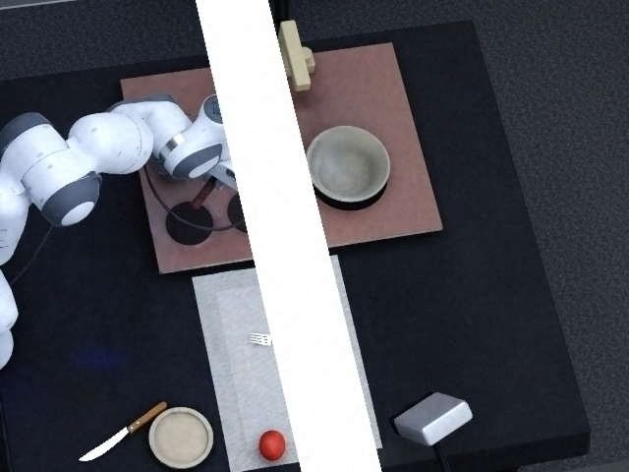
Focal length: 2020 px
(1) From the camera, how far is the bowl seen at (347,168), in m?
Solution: 4.36
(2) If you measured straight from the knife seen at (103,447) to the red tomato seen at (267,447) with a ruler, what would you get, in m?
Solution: 0.33
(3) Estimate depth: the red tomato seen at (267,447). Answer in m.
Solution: 4.02
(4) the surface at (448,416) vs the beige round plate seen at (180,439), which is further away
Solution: beige round plate seen at (180,439)
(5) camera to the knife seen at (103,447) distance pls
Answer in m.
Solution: 4.03
